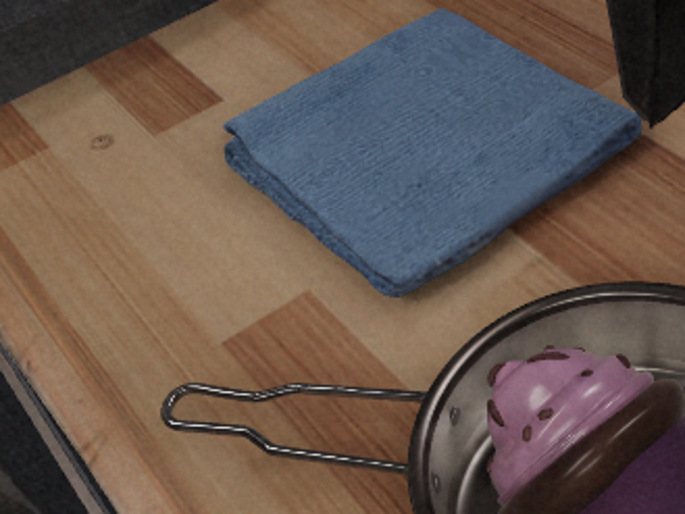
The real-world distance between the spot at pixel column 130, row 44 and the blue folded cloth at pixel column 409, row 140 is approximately 15.2 cm.
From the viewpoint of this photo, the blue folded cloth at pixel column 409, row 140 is 34.9 cm away.
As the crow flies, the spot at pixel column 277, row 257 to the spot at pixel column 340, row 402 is 6.5 cm.
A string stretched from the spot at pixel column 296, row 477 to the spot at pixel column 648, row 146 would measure 15.9 cm.
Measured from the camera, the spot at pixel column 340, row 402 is 28.6 cm away.
